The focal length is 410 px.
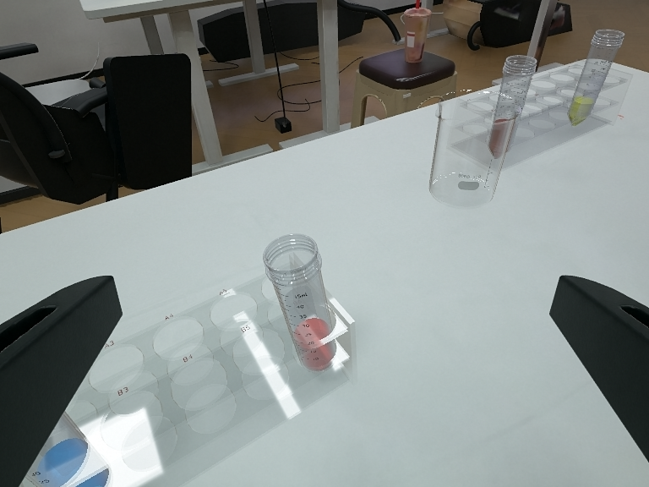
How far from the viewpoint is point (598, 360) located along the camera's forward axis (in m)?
0.076

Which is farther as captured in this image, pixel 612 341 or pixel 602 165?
pixel 602 165

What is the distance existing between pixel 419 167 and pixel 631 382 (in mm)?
457

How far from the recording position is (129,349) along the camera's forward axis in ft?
1.067

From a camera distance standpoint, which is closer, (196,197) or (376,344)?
(376,344)

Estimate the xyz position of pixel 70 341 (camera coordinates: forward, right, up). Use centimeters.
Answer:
(7.4, -4.5, -1.8)

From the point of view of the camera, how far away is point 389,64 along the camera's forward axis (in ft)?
4.869

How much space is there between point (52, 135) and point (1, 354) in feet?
2.983

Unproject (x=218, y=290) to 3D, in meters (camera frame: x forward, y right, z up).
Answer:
(0.368, -0.094, -0.042)

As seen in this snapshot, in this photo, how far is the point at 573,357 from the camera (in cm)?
30.4

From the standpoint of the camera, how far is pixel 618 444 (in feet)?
0.844

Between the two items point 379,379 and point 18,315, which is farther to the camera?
point 379,379

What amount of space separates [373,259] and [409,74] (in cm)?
119.8

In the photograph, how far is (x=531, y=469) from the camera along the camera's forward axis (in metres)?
0.249

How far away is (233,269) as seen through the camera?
1.271 feet

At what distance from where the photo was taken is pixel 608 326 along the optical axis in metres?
0.074
